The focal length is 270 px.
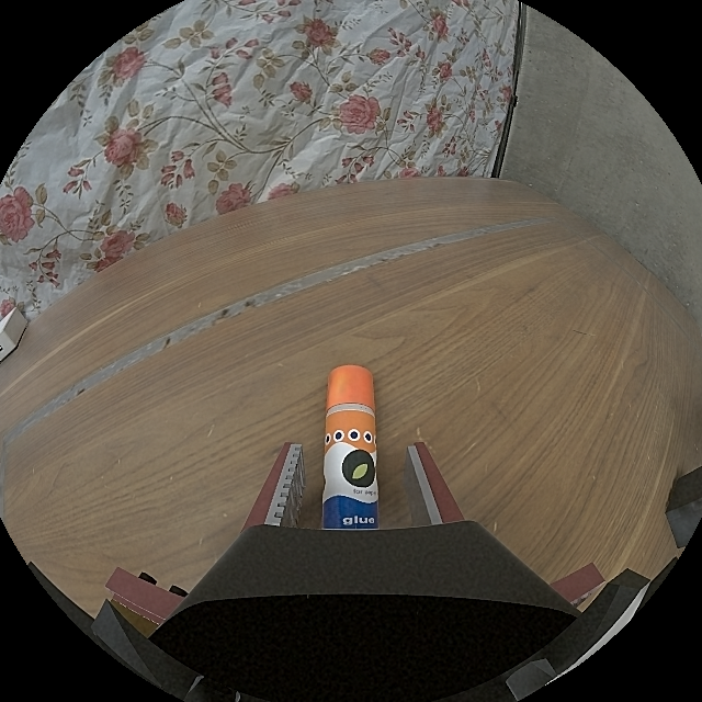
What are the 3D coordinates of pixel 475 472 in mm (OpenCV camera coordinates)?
(74, 72, 135)

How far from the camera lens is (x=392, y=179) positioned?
481 mm

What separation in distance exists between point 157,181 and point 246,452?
396 mm

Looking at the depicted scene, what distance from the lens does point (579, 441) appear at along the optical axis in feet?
0.458

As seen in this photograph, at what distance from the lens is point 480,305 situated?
8.91 inches

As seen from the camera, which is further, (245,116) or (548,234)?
(548,234)

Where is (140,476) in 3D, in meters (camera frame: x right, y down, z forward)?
(-0.140, 0.083, 0.125)

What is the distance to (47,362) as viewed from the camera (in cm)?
17.9

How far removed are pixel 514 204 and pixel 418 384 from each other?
54.2 centimetres

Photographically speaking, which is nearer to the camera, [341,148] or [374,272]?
[374,272]

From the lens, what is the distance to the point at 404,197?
401mm

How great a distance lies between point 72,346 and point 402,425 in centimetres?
36.9

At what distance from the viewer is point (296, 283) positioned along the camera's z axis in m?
0.242

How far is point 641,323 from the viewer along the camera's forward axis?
0.227 meters

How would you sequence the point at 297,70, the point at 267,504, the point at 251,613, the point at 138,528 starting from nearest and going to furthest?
the point at 251,613, the point at 267,504, the point at 138,528, the point at 297,70

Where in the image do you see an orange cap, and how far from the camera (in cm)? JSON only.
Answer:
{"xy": [342, 381], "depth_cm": 14.5}

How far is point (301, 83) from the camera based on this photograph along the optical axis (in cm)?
26.5

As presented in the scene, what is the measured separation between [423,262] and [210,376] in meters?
0.231
